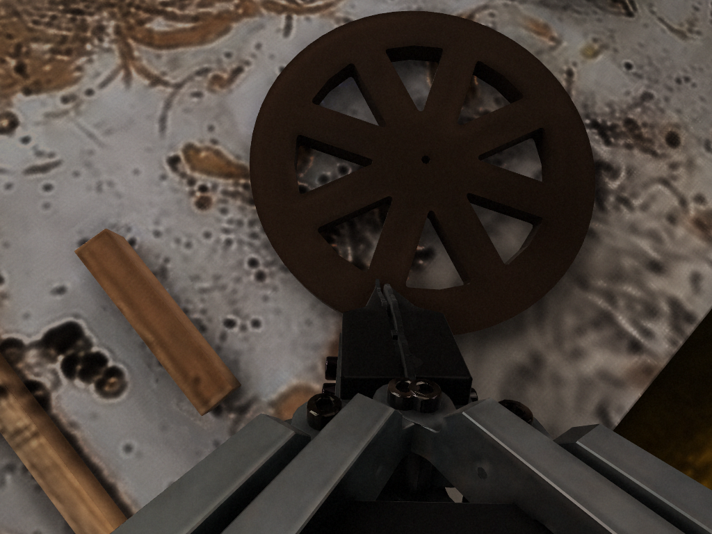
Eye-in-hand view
lens-to-point at (487, 123) distance = 0.146 m.
the brown spoked wheel at (429, 165) depth value = 0.141 m.
the short wooden block at (147, 313) range from camera = 0.123 m.
